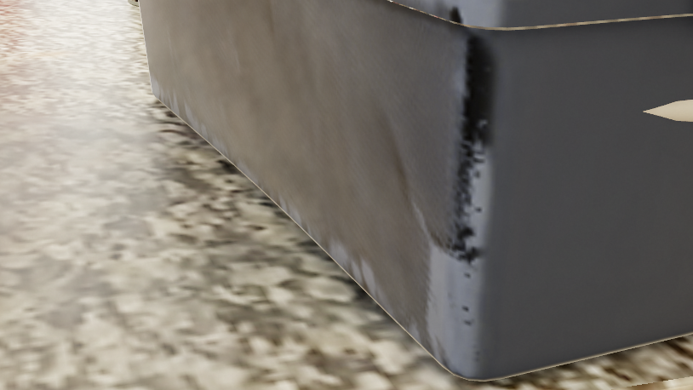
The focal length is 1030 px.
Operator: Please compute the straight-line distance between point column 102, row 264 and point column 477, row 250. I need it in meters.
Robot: Approximately 0.129 m
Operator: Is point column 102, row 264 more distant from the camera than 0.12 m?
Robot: Yes
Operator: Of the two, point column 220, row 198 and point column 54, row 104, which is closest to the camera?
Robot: Point column 220, row 198
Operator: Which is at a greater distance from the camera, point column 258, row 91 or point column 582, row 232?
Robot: Point column 258, row 91
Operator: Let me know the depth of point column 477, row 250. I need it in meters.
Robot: Approximately 0.232 m
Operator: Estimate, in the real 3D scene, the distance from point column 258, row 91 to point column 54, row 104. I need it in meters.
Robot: Approximately 0.165 m
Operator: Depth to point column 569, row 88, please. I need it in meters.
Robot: Approximately 0.221 m
